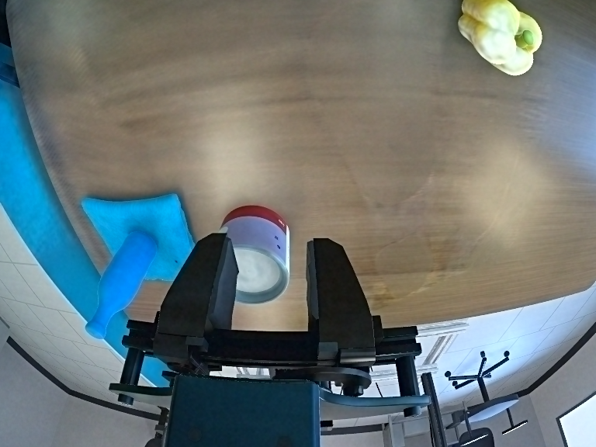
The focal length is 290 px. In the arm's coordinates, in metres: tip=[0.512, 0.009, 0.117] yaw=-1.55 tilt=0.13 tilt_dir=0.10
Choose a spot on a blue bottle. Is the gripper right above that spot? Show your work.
Blue bottle: at (136, 250)
Going straight down, the gripper lands at: (285, 145)
Gap right in the picture ≈ -0.132 m
Gap up in the picture ≈ -0.075 m
Picture right, in the arm's axes = (cos(yaw), sin(yaw)) = (cos(-1.55), sin(-1.55)) = (0.021, -1.000)
Picture up, in the arm's axes = (-sin(yaw), cos(yaw)) = (1.000, 0.021)
Move = gap right * picture right + gap up * picture up = -0.132 * (0.021, -1.000) + (-0.075) * (1.000, 0.021) = (-0.078, 0.130) m
Target = tip + move = (0.512, 0.009) + (-0.078, 0.130) = (0.434, 0.139) m
Length of the move = sqrt((-0.078)^2 + 0.130^2) = 0.152 m
Lined up (within 0.02 m)? 0.152 >= 0.02, so no
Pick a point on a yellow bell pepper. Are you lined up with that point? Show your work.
Yellow bell pepper: at (507, 35)
Going straight down, the gripper lands at: (285, 145)
Gap right in the picture ≈ 0.136 m
Gap up in the picture ≈ 0.101 m
Picture right, in the arm's axes = (cos(yaw), sin(yaw)) = (cos(-1.55), sin(-1.55)) = (0.021, -1.000)
Picture up, in the arm's axes = (-sin(yaw), cos(yaw)) = (1.000, 0.021)
Move = gap right * picture right + gap up * picture up = 0.136 * (0.021, -1.000) + 0.101 * (1.000, 0.021) = (0.104, -0.134) m
Target = tip + move = (0.512, 0.009) + (0.104, -0.134) = (0.616, -0.125) m
Length of the move = sqrt(0.104^2 + (-0.134)^2) = 0.170 m
Lined up (within 0.02 m)? 0.170 >= 0.02, so no
